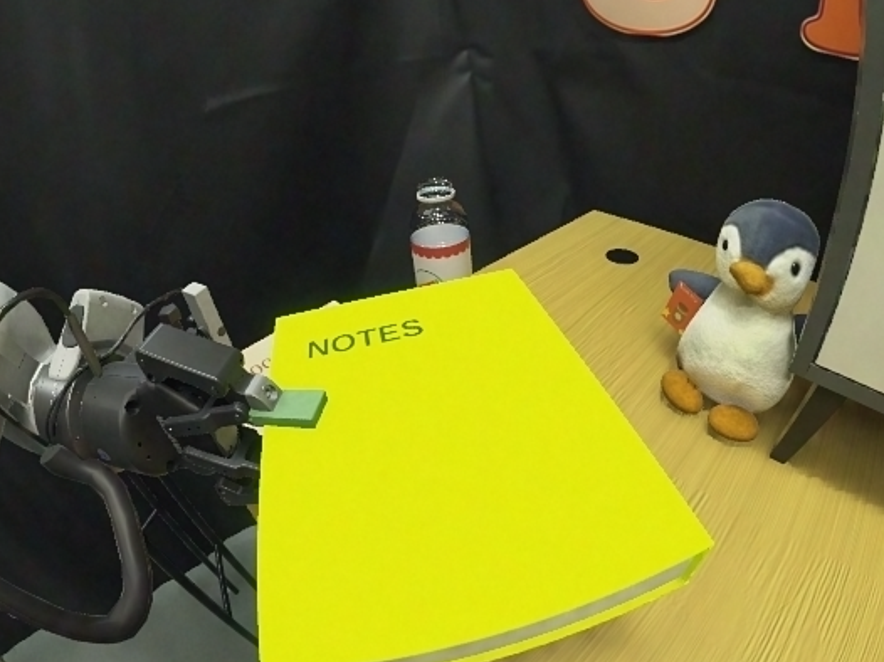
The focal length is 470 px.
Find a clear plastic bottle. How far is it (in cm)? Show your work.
Location: (432, 217)
Edge pixels: (410, 234), (468, 227)
Span in pixels = √((468 − 410)² + (234 − 227)²) = 58 px
Real span ≈ 6.2 cm
Depth = focal length × real span ÷ span in pixels = 470 × 6.2 ÷ 58 = 50.2 cm
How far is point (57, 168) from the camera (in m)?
0.547
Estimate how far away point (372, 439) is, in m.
0.214
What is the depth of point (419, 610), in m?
0.140
